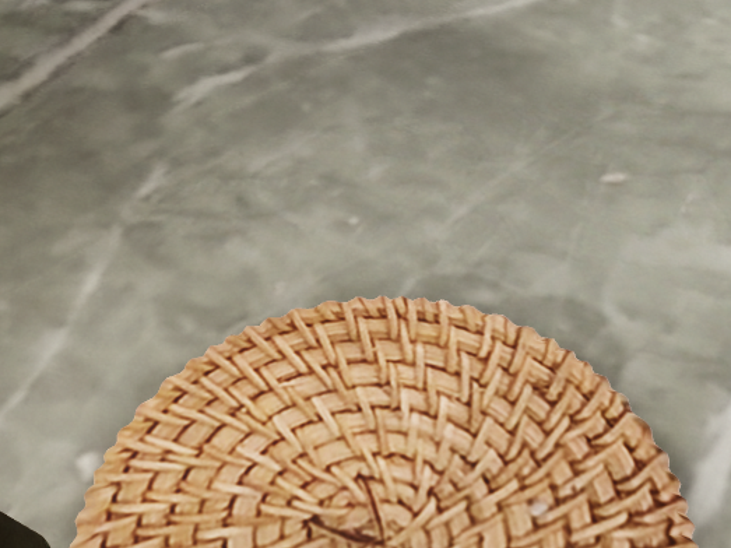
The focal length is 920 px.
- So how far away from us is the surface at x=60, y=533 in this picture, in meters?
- 0.157 m.
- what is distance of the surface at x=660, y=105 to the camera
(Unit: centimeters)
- 21.5 cm.
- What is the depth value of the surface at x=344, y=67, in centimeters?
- 22.9 cm.
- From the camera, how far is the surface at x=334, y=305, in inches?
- 6.9 in.
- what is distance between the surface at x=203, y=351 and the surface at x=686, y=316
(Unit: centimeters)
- 9.4 cm.
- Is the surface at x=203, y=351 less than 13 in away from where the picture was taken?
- Yes.
